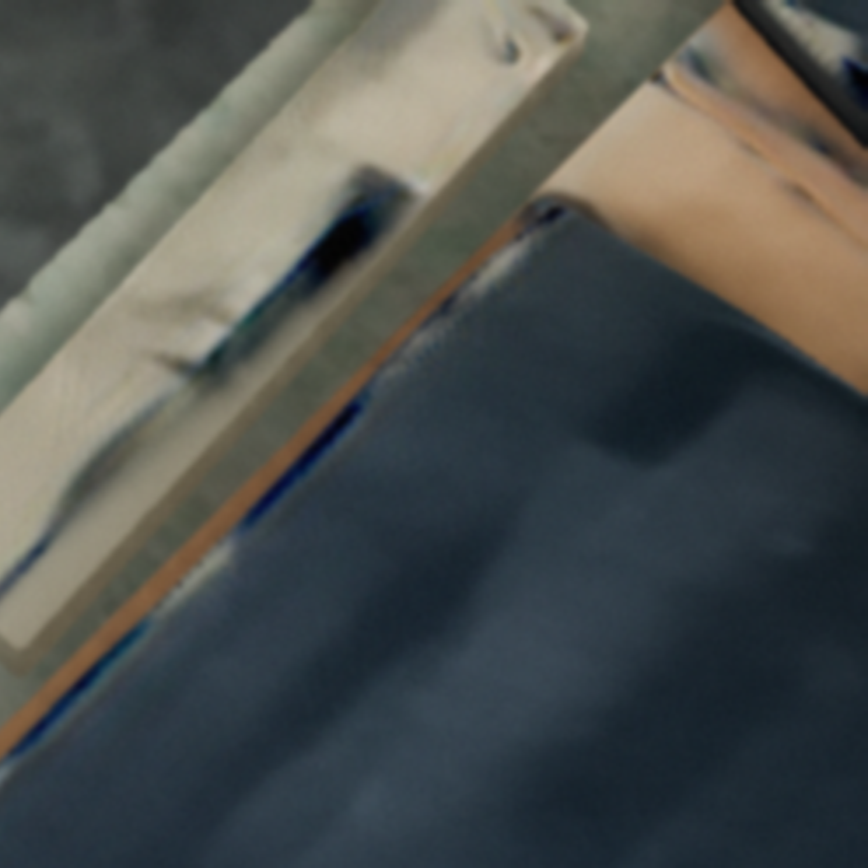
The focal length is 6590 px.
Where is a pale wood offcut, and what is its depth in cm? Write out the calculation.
Location: (201, 365)
Edge pixels: (168, 232), (309, 359)
Apparent size = √((309 − 168)² + (359 − 232)²) = 190 px
Physical size ≈ 3.2 cm
Depth = focal length × physical size ÷ apparent size = 6590 × 3.2 ÷ 190 = 111.0 cm
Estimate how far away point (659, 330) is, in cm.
109.1
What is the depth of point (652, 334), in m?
1.091
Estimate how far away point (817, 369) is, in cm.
108.4
